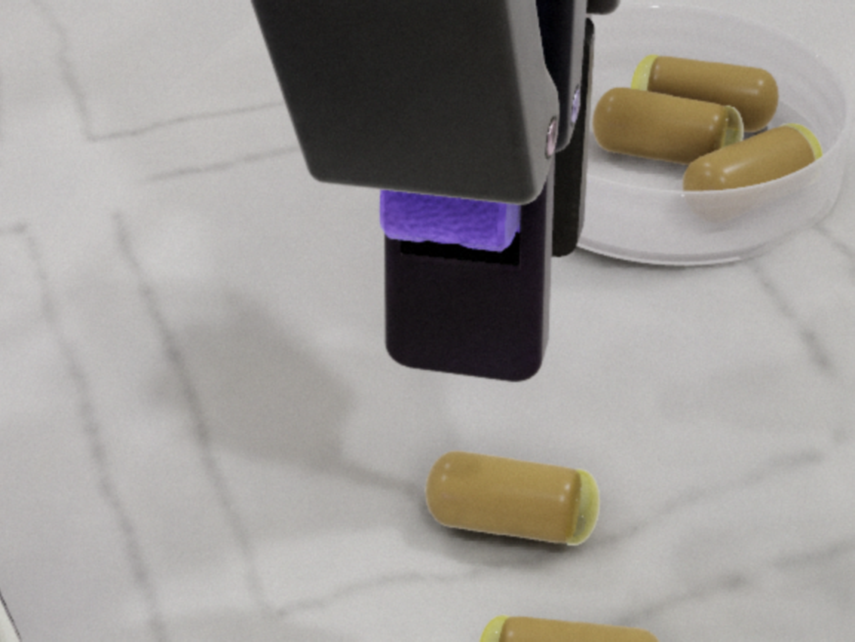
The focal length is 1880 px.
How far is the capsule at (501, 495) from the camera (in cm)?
29.0
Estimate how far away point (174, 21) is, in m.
0.416
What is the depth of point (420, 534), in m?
0.306
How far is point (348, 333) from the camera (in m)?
0.332
